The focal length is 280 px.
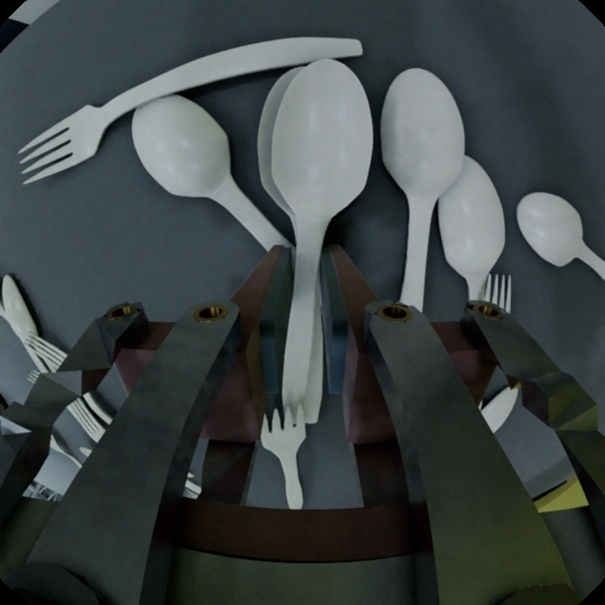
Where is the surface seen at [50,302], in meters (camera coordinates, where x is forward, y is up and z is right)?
(0.128, 0.000, -0.159)

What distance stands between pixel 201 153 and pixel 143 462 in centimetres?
9.8

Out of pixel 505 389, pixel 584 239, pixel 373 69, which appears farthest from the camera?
pixel 505 389

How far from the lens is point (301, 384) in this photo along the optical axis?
5.17 inches

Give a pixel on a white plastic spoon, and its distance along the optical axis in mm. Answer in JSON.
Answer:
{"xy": [473, 234], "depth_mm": 95}

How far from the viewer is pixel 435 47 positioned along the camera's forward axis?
2.88 inches

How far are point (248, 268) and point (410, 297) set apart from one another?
0.070 metres

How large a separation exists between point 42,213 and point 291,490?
24.4 cm

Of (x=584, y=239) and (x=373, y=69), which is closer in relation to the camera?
(x=373, y=69)

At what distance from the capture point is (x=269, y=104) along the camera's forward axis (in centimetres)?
8.0

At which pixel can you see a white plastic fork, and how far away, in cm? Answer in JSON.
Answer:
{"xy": [174, 80], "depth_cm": 7.5}

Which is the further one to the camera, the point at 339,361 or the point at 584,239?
the point at 584,239

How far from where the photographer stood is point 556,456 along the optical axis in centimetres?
20.2

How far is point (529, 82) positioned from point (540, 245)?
0.082 meters

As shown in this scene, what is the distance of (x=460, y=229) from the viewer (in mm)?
97

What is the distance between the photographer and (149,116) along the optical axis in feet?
0.264

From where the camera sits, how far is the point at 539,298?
4.69 inches

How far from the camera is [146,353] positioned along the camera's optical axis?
4.2 cm

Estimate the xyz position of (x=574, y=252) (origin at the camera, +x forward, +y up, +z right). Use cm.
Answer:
(9.5, 2.6, 14.0)
